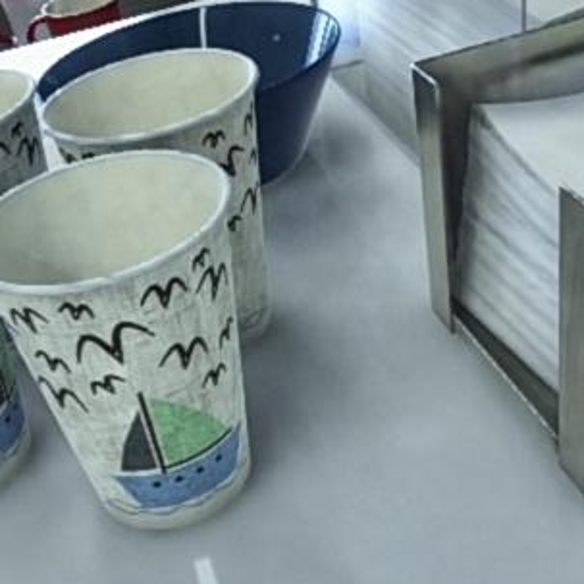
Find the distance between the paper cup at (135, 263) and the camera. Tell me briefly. Estimated at 0.369 m.
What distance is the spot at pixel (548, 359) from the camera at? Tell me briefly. Around 0.367 m.
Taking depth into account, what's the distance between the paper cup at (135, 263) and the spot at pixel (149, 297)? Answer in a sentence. They're about 0.081 m apart.
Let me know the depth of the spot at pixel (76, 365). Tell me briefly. 0.302 m.
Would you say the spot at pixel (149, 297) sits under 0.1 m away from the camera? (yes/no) no
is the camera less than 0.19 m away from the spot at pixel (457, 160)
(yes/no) no
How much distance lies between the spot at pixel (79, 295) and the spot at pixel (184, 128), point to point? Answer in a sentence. The distance is about 0.103 m.
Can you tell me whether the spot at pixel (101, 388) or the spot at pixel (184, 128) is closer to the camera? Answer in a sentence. That's the spot at pixel (101, 388).
